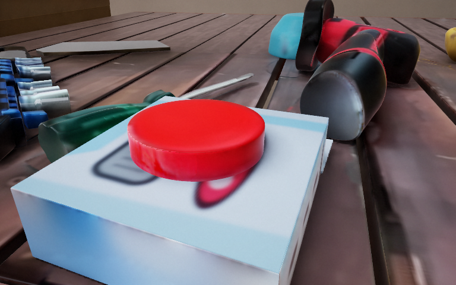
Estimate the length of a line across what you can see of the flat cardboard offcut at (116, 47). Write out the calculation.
True size ≈ 17.9 cm
Endpoints: (36, 49), (167, 46)
Size in the image = sqrt((167 - 36)^2 + (49 - 46)^2) = 131 px
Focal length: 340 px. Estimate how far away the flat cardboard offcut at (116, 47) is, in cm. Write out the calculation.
Distance = focal length * true size / size in the image = 340 * 17.9 / 131 = 46.5 cm
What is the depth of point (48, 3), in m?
0.753
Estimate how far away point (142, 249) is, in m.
0.103
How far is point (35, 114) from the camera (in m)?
0.217
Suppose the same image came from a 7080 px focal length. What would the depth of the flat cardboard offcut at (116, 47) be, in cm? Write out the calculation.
Distance = focal length * true size / size in the image = 7080 * 17.9 / 131 = 967.4 cm
